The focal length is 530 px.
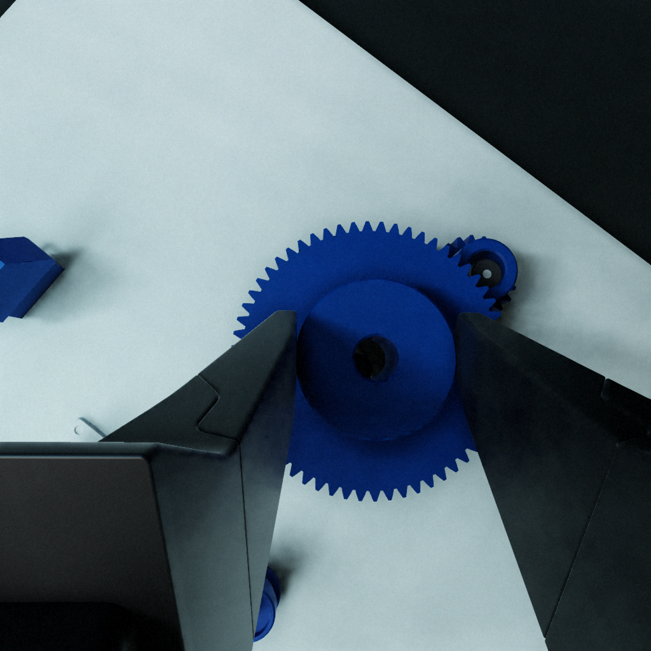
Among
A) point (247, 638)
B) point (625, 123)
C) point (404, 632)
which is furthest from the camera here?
point (625, 123)

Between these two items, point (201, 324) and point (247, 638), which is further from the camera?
point (201, 324)

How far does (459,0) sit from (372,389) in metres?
0.131

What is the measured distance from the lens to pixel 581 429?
0.217ft

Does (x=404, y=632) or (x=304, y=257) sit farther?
(x=404, y=632)

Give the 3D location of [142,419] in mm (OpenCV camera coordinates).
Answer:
(-21, 11, 62)

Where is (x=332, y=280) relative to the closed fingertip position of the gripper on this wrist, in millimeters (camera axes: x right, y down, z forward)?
(-7, -12, 9)

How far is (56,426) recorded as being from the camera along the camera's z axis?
14.4 centimetres

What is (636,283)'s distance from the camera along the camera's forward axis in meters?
0.151

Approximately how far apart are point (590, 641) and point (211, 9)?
17.3 cm

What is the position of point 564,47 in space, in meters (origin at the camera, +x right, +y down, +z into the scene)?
(0.074, -0.086, 0.164)

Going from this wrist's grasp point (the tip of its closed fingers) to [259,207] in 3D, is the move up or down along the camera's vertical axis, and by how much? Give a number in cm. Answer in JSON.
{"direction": "up", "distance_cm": 3.6}

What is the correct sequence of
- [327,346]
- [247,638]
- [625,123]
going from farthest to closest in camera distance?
[625,123] > [327,346] > [247,638]

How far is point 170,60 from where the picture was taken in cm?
15.4

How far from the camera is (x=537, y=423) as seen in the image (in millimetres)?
76

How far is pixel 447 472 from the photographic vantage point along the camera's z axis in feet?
0.476

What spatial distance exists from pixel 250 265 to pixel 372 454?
0.064 meters

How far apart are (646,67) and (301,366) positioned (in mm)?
148

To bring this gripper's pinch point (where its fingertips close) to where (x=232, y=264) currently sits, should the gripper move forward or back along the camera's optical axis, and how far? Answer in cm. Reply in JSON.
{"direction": "forward", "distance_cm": 3.8}

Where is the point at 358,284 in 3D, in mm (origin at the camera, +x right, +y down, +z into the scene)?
(7, -8, 109)

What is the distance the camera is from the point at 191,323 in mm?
147

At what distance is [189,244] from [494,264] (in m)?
0.082

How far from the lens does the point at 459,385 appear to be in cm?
10.6

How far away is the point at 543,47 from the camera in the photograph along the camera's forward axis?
16.4cm

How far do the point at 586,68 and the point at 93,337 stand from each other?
0.167m

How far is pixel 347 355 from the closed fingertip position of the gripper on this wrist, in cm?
0.6
